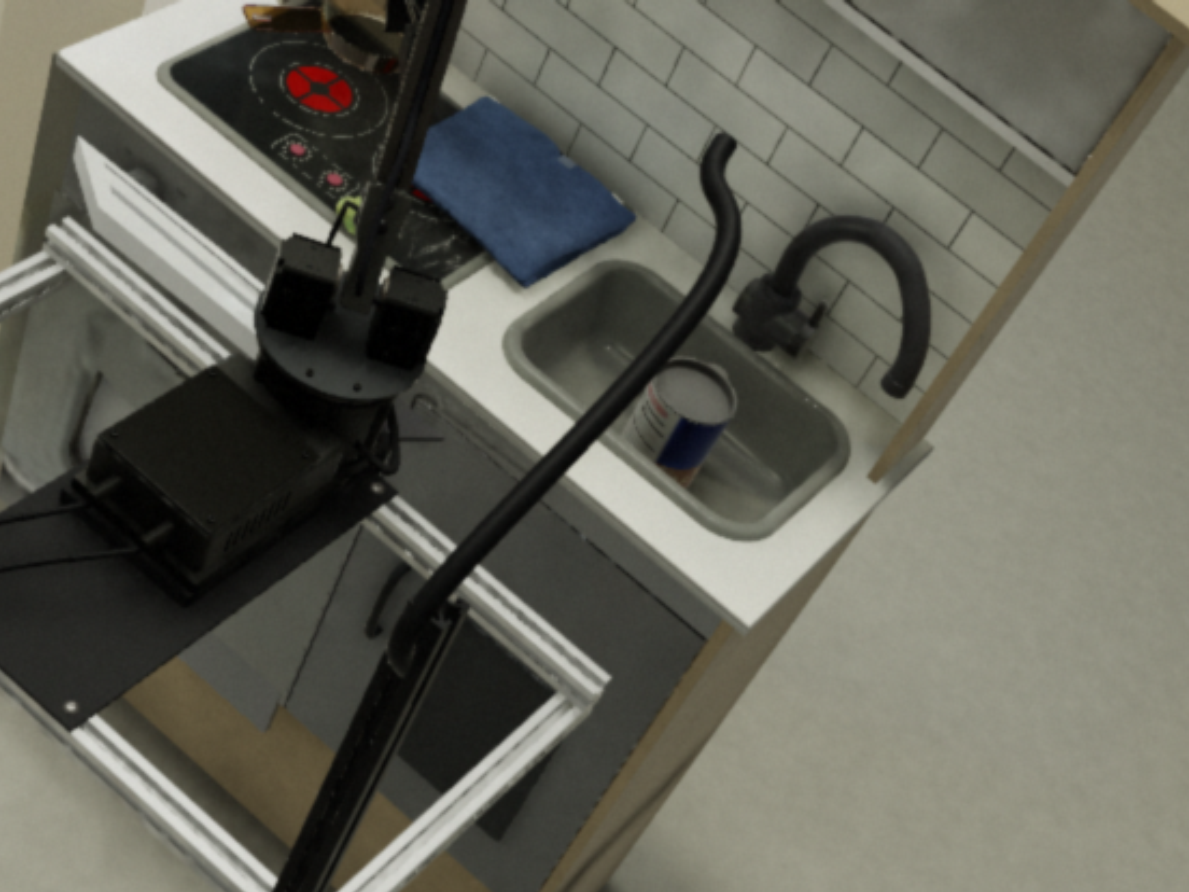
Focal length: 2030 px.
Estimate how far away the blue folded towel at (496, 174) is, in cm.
157.5
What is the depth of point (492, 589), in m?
1.24
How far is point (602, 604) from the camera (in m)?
1.45
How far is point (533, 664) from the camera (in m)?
1.23
